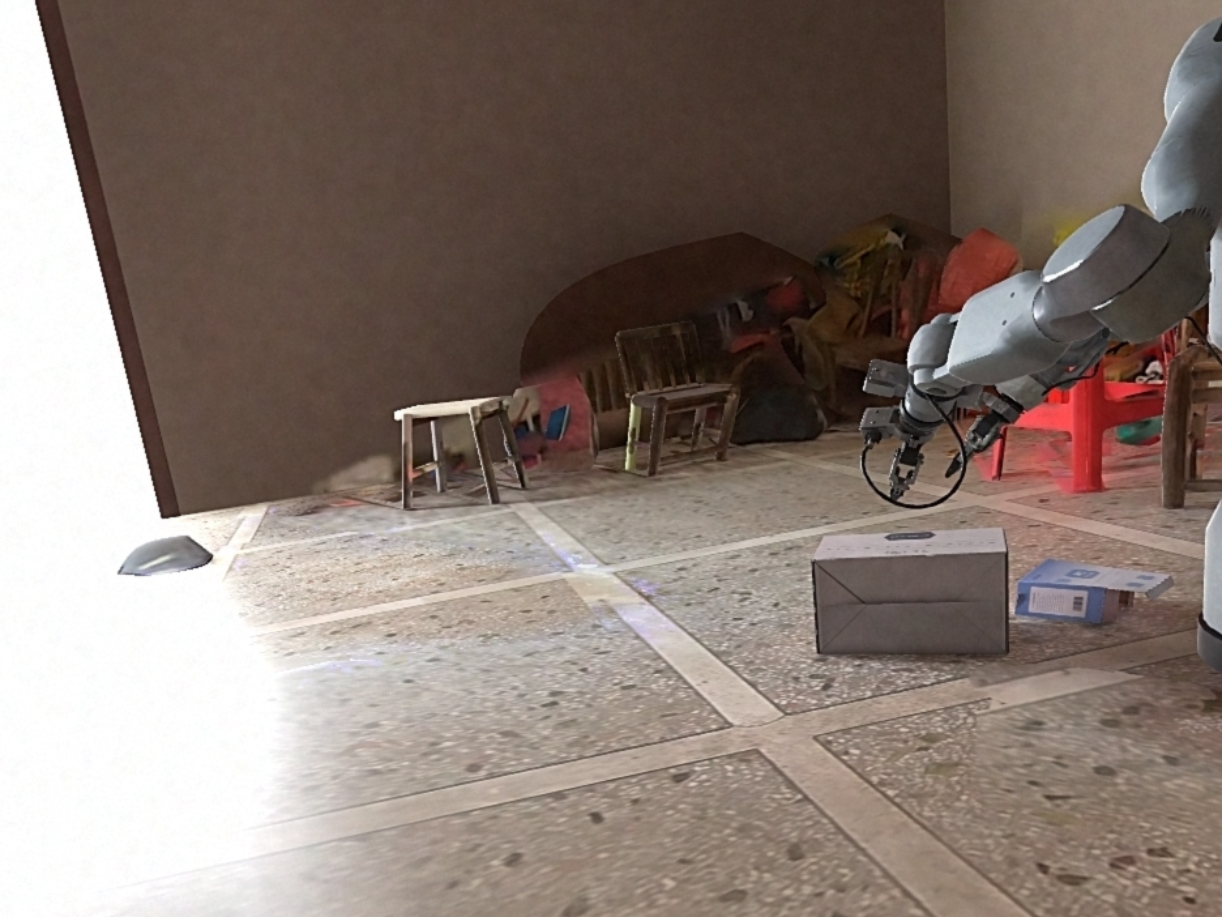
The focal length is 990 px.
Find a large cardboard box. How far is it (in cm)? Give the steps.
Position in the image: (951, 587)
Opposite edges: (813, 591), (1008, 591)
Apparent size = 1008 - 813 = 195 px
Actual size ≈ 28.0 cm
Depth = focal length * actual size / apparent size = 990 * 28.0 / 195 = 142.2 cm
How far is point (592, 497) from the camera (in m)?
3.315
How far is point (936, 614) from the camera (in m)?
1.508
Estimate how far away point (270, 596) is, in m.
2.545
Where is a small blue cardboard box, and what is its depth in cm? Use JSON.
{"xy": [1099, 601], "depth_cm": 154.0}
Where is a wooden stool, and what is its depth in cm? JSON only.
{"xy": [492, 409], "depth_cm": 345.0}
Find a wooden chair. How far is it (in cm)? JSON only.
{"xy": [1176, 457], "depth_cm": 212.3}
